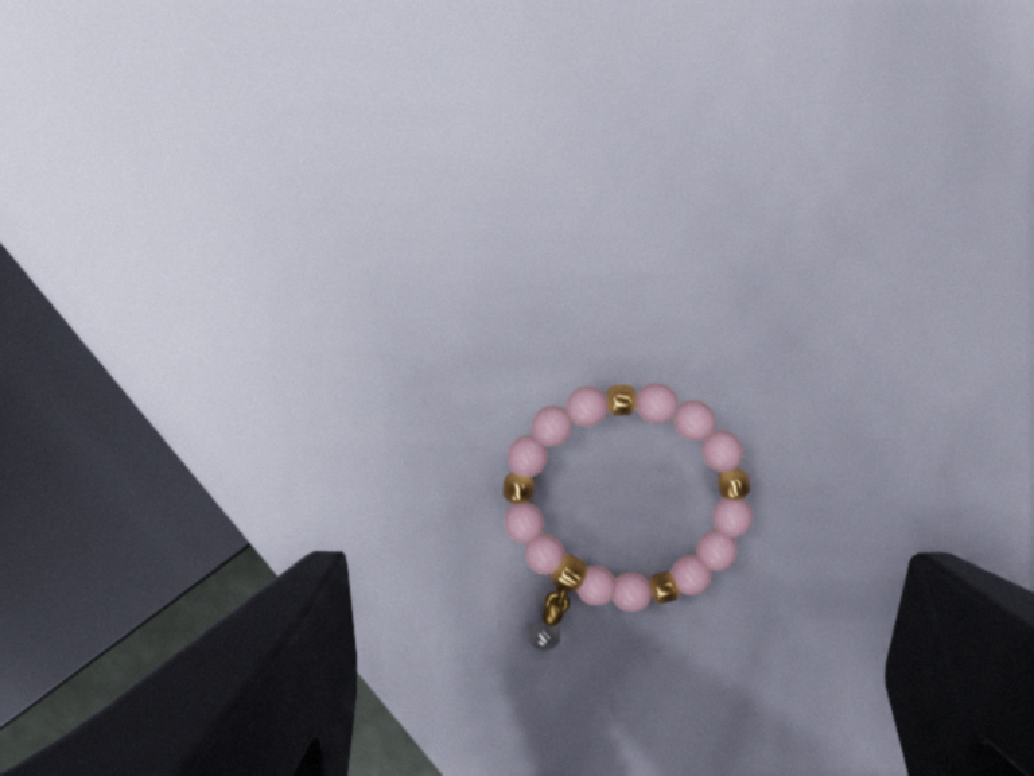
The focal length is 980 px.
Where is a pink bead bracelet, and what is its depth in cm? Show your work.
Location: (625, 398)
Edges: (506, 531), (748, 478)
Size in the image = √((748 − 506)² + (531 − 478)²) = 248 px
Actual size ≈ 2.6 cm
Distance from the camera = focal length × actual size / size in the image = 980 × 2.6 / 248 = 10.3 cm
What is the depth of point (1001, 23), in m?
0.097
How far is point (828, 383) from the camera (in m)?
0.104
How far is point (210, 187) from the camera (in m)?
0.100
